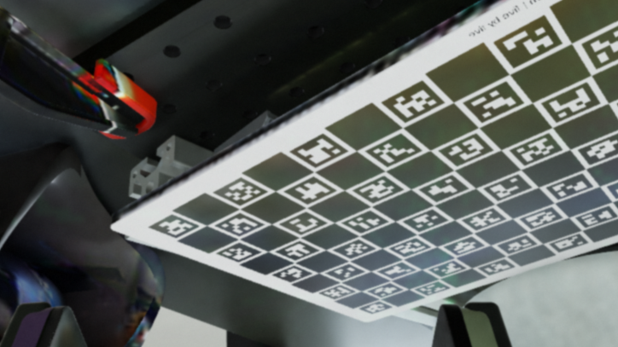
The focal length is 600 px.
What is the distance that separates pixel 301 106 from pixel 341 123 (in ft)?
0.048

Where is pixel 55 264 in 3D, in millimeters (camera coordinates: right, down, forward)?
(-161, 58, 378)

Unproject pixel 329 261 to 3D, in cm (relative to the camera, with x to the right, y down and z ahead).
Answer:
(1.0, 4.5, 30.3)

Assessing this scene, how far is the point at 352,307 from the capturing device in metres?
0.364

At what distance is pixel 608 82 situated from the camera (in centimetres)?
19.9

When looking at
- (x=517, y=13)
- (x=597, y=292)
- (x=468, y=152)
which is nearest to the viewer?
(x=517, y=13)

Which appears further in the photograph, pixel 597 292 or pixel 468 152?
pixel 597 292

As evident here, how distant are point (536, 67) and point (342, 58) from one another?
82mm

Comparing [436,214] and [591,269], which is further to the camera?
[591,269]

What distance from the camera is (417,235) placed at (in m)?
0.286

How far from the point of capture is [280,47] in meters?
0.236

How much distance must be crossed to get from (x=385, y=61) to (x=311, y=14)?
50mm

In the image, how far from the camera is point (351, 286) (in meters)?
0.335

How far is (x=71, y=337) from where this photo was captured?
0.293ft

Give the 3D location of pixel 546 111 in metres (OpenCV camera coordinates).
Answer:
(0.084, -0.022, 0.210)

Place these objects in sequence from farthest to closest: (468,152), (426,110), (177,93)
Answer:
(177,93)
(468,152)
(426,110)

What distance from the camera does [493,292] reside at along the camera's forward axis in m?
0.351

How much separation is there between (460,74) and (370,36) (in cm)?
5.7

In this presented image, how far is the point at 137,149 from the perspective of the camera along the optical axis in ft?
0.938

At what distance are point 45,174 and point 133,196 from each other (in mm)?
41

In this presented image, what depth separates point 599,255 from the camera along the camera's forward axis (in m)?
0.324

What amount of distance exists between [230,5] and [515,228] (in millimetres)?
171
